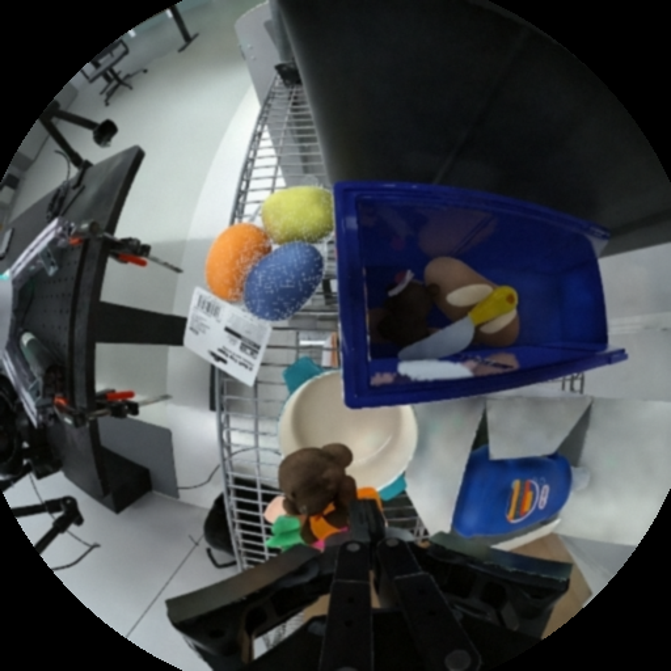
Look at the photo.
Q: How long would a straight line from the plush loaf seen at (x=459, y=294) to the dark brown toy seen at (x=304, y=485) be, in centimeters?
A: roughly 20.3 cm
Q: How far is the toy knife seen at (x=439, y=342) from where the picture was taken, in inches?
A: The camera is 8.6 in from the toy knife seen at (x=439, y=342).
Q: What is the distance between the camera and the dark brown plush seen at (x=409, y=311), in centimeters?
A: It's 22.2 cm away.
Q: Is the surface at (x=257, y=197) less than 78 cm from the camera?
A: no
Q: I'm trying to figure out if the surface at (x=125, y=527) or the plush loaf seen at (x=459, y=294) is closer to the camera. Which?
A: the plush loaf seen at (x=459, y=294)
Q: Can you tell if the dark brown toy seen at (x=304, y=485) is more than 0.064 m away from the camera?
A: yes
